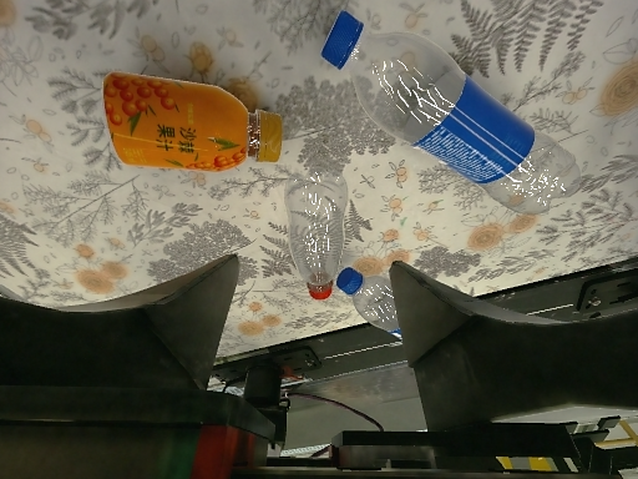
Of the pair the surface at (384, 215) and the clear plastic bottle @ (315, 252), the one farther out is the surface at (384, 215).
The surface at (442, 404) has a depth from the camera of 97 millimeters.
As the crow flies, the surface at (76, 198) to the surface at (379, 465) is 363 millimeters.
